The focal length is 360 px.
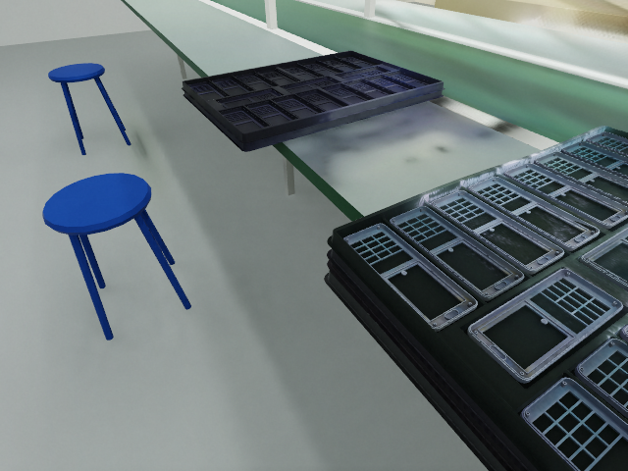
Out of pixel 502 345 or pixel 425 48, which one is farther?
pixel 425 48

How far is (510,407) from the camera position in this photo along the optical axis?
9.26 inches

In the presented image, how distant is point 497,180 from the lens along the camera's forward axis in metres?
0.47

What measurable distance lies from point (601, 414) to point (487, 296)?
107mm

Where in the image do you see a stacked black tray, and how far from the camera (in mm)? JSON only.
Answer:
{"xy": [506, 406], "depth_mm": 236}

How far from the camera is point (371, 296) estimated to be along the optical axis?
34.3cm

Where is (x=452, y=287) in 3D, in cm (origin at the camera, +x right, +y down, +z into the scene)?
(12.6, 4.7, 33.0)

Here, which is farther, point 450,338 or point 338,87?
point 338,87

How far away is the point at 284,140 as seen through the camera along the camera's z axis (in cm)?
68.8

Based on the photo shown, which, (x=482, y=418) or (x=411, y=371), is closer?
(x=482, y=418)

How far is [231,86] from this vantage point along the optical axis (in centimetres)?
88.4

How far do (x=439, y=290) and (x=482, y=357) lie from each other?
0.244ft

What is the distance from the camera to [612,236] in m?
0.37

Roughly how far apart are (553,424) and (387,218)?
233mm

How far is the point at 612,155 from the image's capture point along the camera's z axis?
514 mm

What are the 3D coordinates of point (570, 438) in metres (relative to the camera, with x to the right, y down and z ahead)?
(0.164, 0.129, 0.232)

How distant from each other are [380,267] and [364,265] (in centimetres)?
2.4

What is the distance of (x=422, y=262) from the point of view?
1.168 feet
